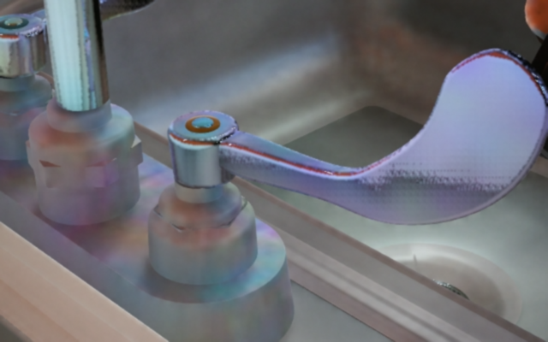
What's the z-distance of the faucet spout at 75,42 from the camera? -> About 338 mm
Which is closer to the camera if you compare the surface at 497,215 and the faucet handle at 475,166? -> The faucet handle at 475,166
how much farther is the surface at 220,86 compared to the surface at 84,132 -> About 345 mm
